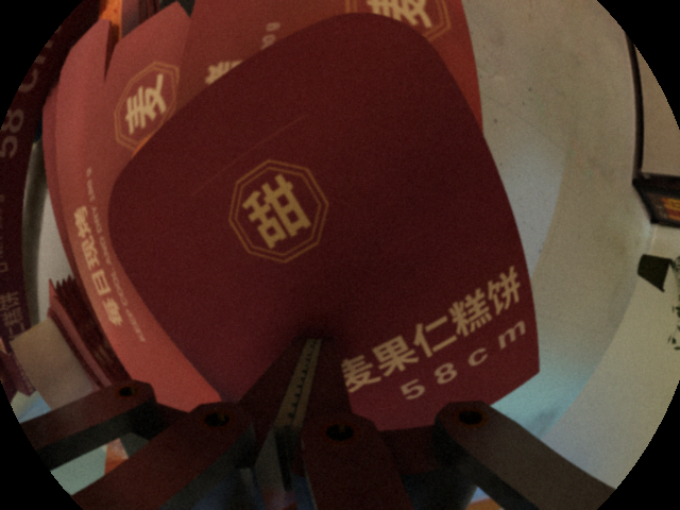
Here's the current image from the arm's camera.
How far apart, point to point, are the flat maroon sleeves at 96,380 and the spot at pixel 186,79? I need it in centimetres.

about 22.7 centimetres

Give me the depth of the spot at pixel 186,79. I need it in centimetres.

about 6.7 centimetres

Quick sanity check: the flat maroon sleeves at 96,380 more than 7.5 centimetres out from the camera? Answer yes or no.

yes

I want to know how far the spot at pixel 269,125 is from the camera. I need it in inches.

about 2.8 inches

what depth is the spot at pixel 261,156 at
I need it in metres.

about 0.074 metres

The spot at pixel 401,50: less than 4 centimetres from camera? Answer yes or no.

no

